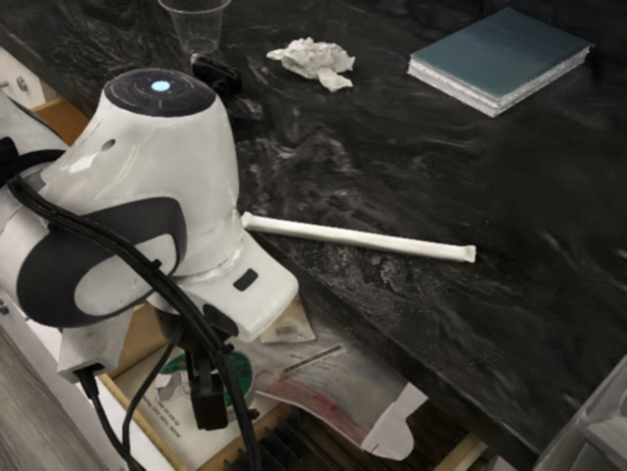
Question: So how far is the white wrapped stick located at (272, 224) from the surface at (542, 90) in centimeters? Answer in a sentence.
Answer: Measured in 3D, the distance from the white wrapped stick located at (272, 224) to the surface at (542, 90) is 45.7 cm.

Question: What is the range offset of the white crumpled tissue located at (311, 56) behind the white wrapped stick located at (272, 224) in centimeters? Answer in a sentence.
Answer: The depth of the white crumpled tissue located at (311, 56) exceeds that of the white wrapped stick located at (272, 224) by 19.9 cm.

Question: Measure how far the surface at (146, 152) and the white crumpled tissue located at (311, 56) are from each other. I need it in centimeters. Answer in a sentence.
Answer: The real-world distance between the surface at (146, 152) and the white crumpled tissue located at (311, 56) is approximately 50.9 cm.

